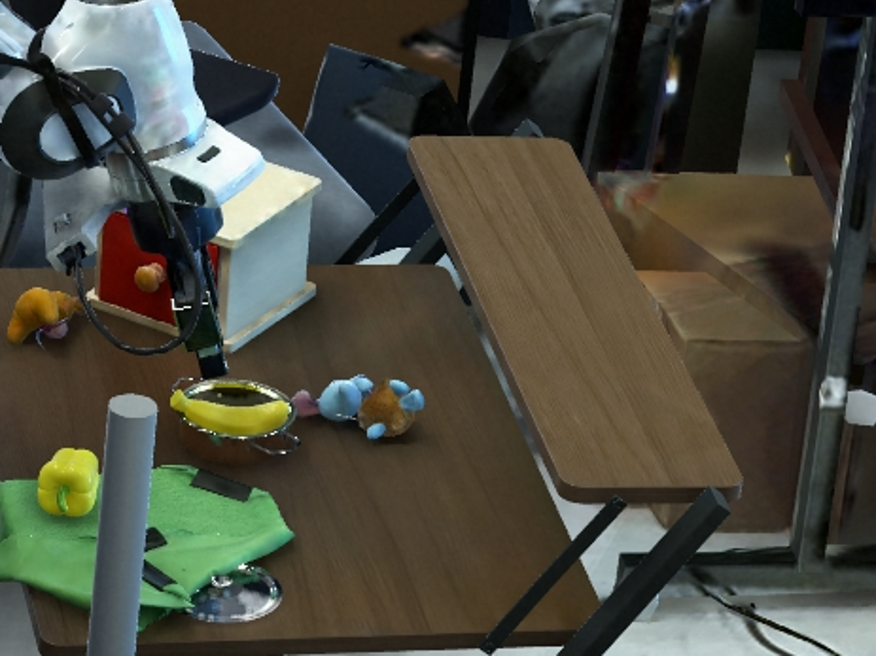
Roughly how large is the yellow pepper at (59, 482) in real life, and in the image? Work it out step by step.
True span ~ 4.7 cm
Edges: (37, 482), (97, 482)
Span in pixels = 97 - 37 = 60 px
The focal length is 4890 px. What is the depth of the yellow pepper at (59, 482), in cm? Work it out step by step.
Distance = focal length * true span / span in pixels = 4890 * 4.7 / 60 = 383.1 cm
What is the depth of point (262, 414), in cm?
404.6
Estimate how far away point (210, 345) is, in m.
3.956
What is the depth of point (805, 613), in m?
5.299
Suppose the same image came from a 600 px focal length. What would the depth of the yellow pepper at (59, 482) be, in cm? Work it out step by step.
Distance = focal length * true span / span in pixels = 600 * 4.7 / 60 = 47.0 cm
